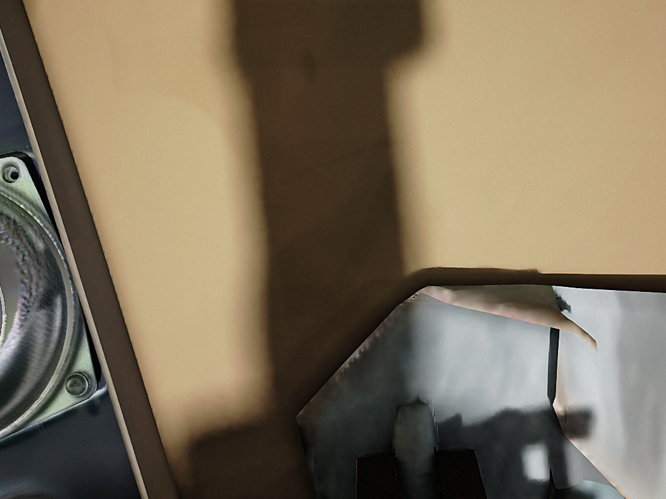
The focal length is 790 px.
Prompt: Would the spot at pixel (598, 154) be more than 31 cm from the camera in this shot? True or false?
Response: false

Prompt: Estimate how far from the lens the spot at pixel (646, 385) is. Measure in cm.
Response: 18.1 cm

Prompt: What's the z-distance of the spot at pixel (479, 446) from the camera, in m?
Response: 0.182 m

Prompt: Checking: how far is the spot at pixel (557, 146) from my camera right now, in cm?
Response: 19.3 cm

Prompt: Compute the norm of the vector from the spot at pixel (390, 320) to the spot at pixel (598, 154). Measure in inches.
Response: 2.6 in

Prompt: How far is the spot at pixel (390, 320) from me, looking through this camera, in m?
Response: 0.185 m

